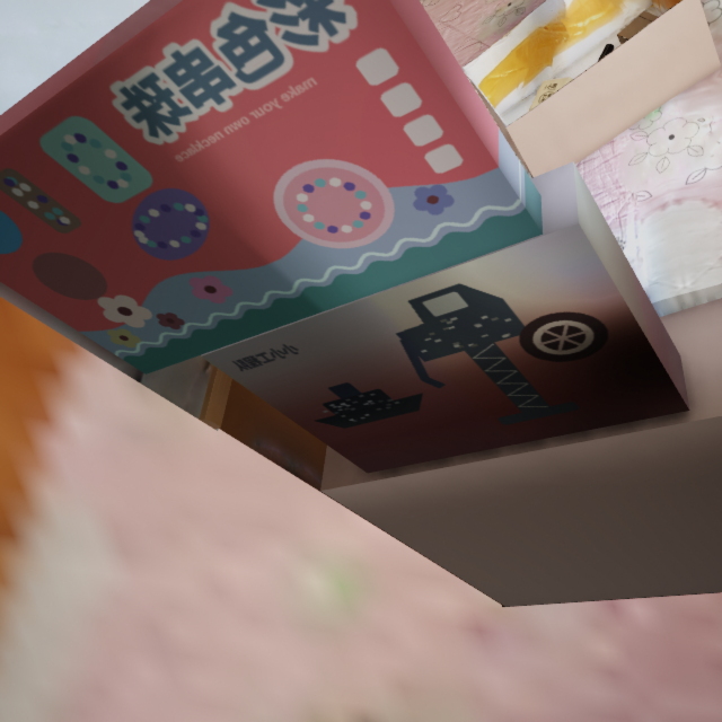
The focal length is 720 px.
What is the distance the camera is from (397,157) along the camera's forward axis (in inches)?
21.30

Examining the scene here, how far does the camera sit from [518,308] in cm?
67.4

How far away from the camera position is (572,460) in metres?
0.91

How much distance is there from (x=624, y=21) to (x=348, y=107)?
0.90 metres

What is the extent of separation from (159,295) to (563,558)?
0.84 m

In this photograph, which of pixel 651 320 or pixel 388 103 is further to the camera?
pixel 651 320

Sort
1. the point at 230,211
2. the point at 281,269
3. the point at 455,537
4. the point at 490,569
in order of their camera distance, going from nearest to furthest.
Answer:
the point at 230,211
the point at 281,269
the point at 455,537
the point at 490,569

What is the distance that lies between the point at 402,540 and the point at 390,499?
0.593 ft

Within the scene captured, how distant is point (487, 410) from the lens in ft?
2.75

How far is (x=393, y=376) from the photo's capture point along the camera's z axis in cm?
79.8

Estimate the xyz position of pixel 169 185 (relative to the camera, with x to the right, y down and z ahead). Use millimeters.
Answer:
(-158, -145, 591)

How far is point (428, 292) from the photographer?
26.33 inches

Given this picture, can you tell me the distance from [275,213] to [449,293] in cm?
17.8

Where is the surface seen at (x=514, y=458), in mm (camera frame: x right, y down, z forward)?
(198, 126, 920)

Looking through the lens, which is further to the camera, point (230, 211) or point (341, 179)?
point (230, 211)

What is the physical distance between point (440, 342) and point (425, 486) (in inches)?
13.86

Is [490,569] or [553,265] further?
[490,569]

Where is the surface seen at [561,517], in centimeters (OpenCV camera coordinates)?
(29.8, 23.3, 106.5)

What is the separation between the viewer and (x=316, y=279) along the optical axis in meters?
0.67

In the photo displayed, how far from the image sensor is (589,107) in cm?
103.7

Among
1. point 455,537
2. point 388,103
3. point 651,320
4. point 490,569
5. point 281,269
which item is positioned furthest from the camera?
point 490,569

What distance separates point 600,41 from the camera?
3.954 ft

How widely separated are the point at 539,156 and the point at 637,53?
0.609ft
